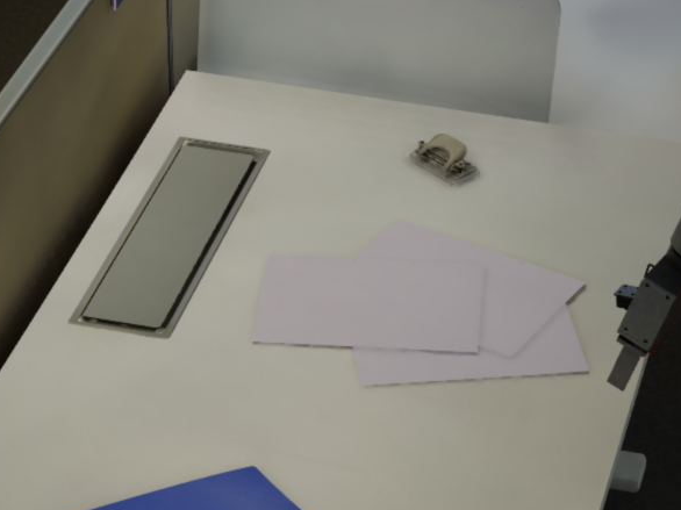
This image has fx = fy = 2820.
1. In terms of depth, which comes first from the camera: point (x=295, y=155) or point (x=459, y=426)?
Point (x=459, y=426).
2. Calculate the distance from point (x=170, y=185) to point (x=459, y=426). (in feet) Roughly is fine. Don't use digits.
Two feet.
3. Pick the nearer of point (x=233, y=485) and point (x=170, y=185).
Point (x=233, y=485).
4. Where along the depth axis is point (x=144, y=407), counting from the camera? (in feet) Roughly is fine. Don't use digits.
Twelve feet.
5. For this image, determine the depth of the pale lavender sheet at (x=355, y=310). (in feet) Roughly is fine. Don't use digits.
Twelve feet.
